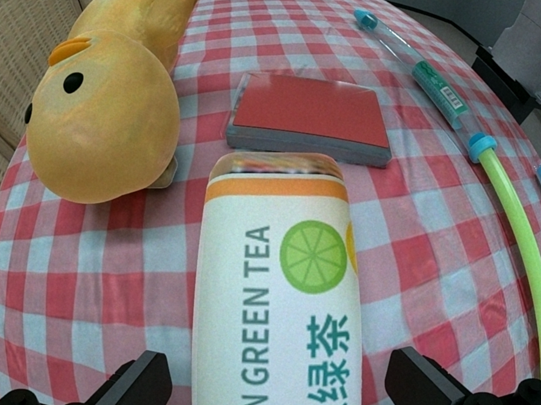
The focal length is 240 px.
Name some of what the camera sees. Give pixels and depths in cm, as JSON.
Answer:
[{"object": "tea bottle", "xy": [283, 228], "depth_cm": 7.8}, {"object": "yellow duck toy", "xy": [131, 131], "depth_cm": 8.8}, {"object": "long toy", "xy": [453, 104], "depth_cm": 17.2}]

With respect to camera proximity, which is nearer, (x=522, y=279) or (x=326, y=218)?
(x=326, y=218)

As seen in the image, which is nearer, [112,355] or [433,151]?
[112,355]

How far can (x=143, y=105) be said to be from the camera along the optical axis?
0.087 metres

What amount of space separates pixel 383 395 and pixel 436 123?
235 millimetres

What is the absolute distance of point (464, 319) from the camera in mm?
110

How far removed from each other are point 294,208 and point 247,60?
21.4cm

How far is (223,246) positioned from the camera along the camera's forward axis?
0.245 ft

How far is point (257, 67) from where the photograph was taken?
0.717 ft

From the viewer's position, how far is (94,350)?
0.328ft

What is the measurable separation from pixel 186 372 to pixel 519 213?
0.263 metres

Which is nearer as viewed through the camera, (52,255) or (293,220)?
(293,220)

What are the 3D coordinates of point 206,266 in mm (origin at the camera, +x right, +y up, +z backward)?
(-20, -21, -74)

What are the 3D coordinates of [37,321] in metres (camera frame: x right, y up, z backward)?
(-0.172, -0.088, -0.101)

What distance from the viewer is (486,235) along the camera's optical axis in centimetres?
13.7

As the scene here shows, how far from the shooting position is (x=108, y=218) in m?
0.141

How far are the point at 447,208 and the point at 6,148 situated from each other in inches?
27.17

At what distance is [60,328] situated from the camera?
0.337 ft
